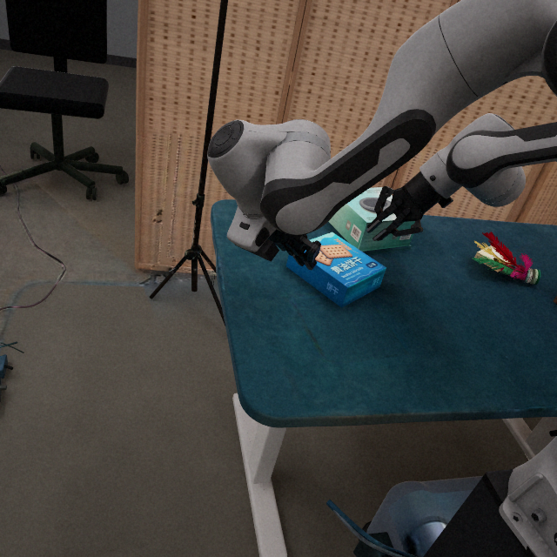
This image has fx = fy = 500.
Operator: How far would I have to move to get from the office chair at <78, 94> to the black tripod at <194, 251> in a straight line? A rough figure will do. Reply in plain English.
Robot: I get 1.0 metres.
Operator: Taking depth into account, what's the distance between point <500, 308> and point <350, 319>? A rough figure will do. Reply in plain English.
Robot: Around 0.4 metres.
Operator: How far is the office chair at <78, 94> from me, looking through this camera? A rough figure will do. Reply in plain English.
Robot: It's roughly 2.3 metres from the lens.
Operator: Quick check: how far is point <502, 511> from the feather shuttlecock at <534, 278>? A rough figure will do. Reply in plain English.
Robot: Roughly 0.7 metres in a straight line.
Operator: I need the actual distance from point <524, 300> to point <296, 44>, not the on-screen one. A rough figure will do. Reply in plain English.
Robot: My estimate is 1.1 metres.
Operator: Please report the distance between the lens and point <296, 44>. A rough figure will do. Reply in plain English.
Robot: Maybe 1.7 metres.
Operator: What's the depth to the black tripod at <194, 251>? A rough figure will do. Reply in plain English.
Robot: The black tripod at <194, 251> sits about 2.0 metres away.
